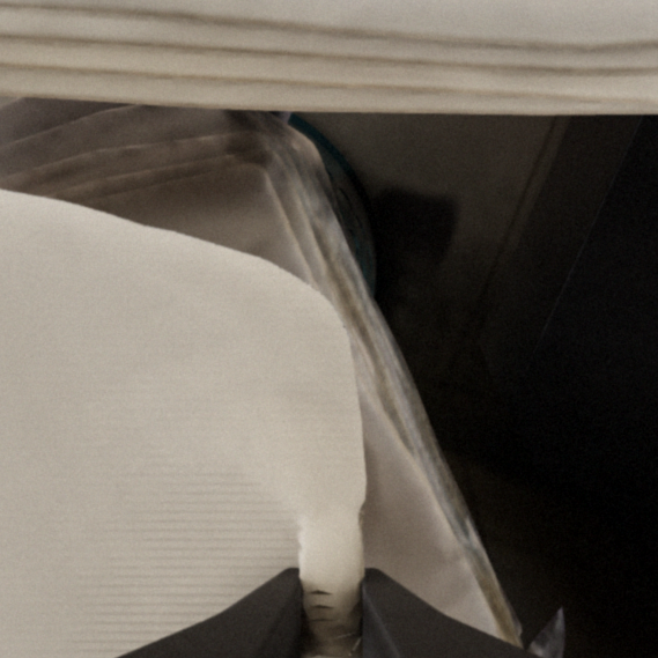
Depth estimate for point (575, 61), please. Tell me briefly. Somewhere near 13.5 cm.
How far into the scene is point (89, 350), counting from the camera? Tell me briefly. Close to 11.5 cm.
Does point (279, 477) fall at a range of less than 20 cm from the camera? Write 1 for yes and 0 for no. 1
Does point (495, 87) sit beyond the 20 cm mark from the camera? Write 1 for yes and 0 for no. 0
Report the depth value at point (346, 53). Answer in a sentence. I'd estimate 13.8 cm.
